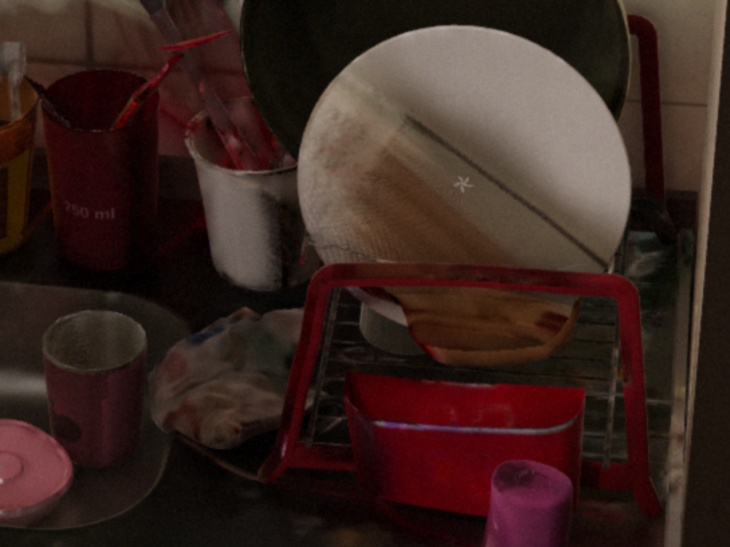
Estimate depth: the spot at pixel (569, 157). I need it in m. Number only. 2.64
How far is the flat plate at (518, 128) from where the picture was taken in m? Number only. 2.64
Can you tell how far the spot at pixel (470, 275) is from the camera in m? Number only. 2.65
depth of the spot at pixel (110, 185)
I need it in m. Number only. 2.96
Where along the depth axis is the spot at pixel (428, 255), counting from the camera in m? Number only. 2.69
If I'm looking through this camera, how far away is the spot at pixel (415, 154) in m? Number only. 2.66
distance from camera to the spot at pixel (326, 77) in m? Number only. 2.83
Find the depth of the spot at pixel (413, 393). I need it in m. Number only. 2.72
